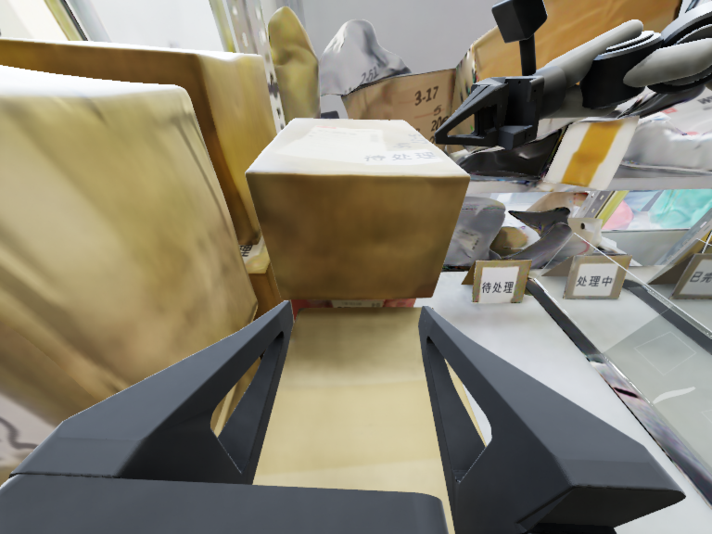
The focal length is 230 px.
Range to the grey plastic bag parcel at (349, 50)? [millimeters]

407

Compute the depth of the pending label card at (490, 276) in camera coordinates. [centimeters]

46.3

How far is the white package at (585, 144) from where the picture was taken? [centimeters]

40.8

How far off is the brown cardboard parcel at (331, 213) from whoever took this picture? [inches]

6.0

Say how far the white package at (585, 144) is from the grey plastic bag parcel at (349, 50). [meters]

0.451

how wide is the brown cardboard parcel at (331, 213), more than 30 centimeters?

No.

